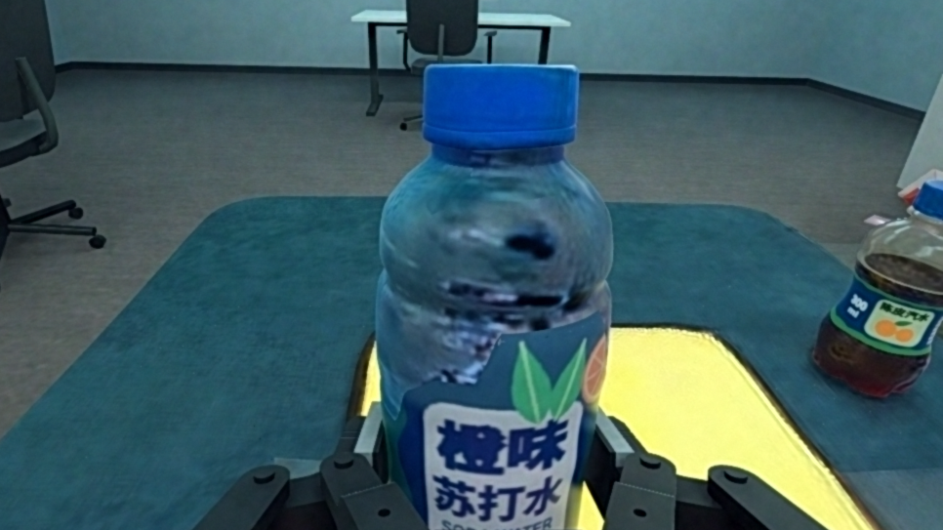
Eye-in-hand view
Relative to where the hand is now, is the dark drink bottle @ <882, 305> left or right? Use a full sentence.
Relative to my fingers, the dark drink bottle @ <882, 305> is on my right.
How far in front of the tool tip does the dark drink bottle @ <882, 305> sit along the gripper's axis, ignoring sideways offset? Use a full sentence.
The remaining forward travel before the fingers are even with the dark drink bottle @ <882, 305> is 162 millimeters.
